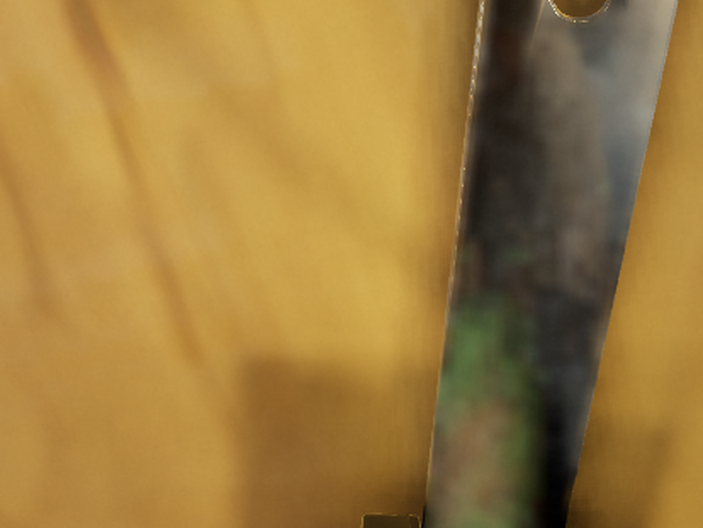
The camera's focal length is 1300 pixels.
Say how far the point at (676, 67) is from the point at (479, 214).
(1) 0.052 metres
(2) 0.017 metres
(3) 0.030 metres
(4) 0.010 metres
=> 3
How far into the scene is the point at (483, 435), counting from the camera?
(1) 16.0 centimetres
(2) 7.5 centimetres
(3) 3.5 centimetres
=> 1
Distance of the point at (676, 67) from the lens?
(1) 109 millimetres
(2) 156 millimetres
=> 2
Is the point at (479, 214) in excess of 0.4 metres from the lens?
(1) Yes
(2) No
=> 2
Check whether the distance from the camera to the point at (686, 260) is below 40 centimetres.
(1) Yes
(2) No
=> 1
